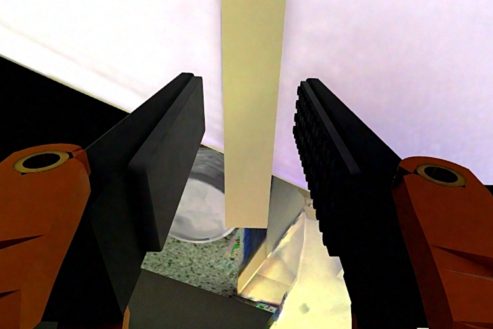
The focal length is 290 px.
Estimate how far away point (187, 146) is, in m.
0.081
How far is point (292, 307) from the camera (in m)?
0.714
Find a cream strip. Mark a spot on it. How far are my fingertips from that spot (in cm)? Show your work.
Where the fingertips would meet: pixel (249, 106), depth ≈ 10.6 cm
Cream strip: pixel (248, 146), depth ≈ 14.5 cm
Ahead = object depth − fingertip depth = 14.5 − 10.6 = 3.9 cm
Right of the fingertips ≈ -0.2 cm
Down from the fingertips ≈ 1.0 cm
Total distance = √(ahead² + right² + down²) = √(3.9² + (-0.2)² + 1.0²) = 4.0 cm
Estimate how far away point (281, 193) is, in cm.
72.0
